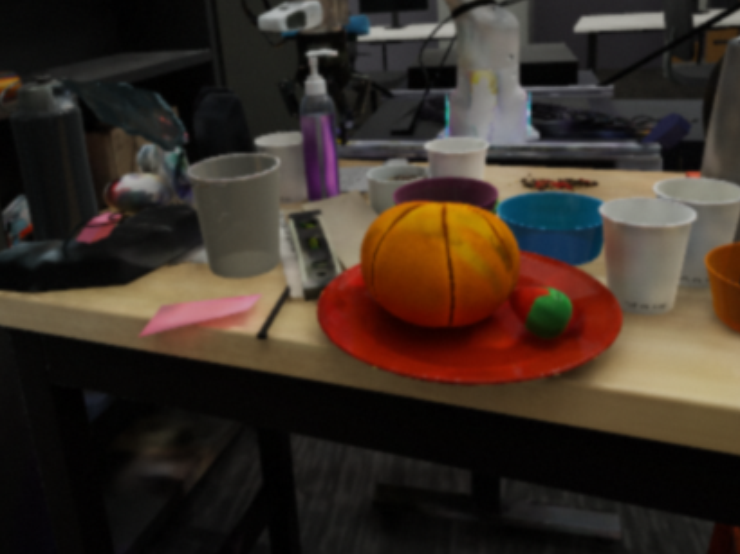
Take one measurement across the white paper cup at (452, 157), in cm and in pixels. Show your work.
Physical size ≈ 6.9 cm
Edge pixels: (428, 156), (485, 159)
Size in pixels = √((485 − 428)² + (159 − 156)²) = 57 px
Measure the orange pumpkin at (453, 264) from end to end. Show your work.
Physical size ≈ 13.4 cm
Edge pixels: (360, 264), (519, 264)
Size in pixels = 519 − 360 = 159 px
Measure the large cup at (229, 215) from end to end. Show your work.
Physical size ≈ 14.3 cm
Edge pixels: (229, 155), (229, 277)
Size in pixels = 277 − 155 = 122 px
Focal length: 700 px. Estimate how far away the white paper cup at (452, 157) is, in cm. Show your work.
Distance from the camera = focal length × physical size / size in pixels = 700 × 6.9 / 57 = 84.7 cm
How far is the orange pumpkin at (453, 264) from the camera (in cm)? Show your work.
Distance from the camera = focal length × physical size / size in pixels = 700 × 13.4 / 159 = 59.0 cm
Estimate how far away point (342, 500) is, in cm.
177.6
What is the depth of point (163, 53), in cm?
181.0
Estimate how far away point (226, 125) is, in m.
0.87
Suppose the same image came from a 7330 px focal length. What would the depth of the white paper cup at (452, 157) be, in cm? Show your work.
Distance from the camera = focal length × physical size / size in pixels = 7330 × 6.9 / 57 = 887.3 cm
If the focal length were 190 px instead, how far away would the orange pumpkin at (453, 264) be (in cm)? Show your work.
Distance from the camera = focal length × physical size / size in pixels = 190 × 13.4 / 159 = 16.0 cm
